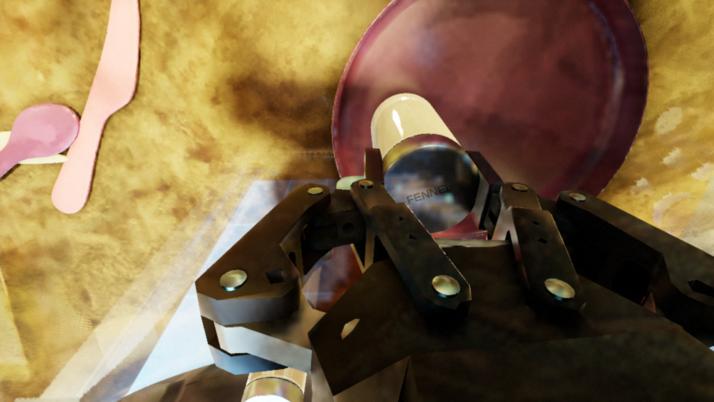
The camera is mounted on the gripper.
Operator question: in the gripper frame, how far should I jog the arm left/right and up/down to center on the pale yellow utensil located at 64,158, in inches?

left 9.3, down 0.9

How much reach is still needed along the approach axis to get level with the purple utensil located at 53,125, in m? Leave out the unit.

0.068

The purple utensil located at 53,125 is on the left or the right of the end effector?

left

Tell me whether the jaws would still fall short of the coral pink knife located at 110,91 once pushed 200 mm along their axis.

No.

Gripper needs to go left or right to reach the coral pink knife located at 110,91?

left

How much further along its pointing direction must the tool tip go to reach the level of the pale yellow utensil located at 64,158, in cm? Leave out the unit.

7.0

